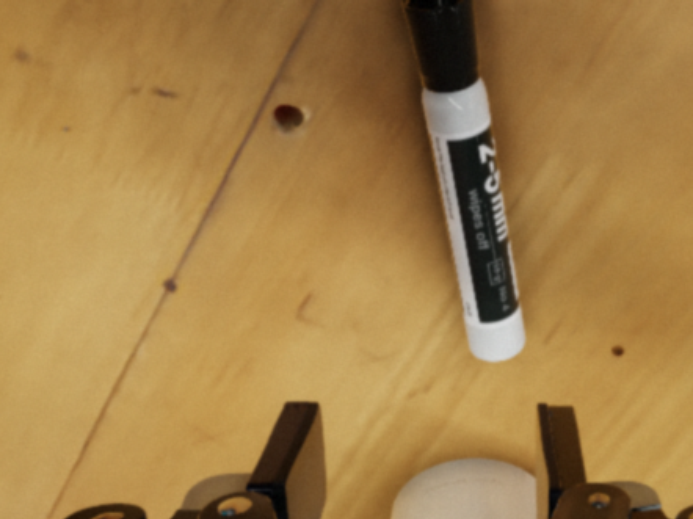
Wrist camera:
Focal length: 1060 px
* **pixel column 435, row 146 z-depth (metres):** 0.288
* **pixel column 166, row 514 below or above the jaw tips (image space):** below
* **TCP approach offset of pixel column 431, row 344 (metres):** 0.126
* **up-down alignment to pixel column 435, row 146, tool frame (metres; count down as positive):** -0.045
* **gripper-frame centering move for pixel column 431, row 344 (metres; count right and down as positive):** -0.006, 0.027
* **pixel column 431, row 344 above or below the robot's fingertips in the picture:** above
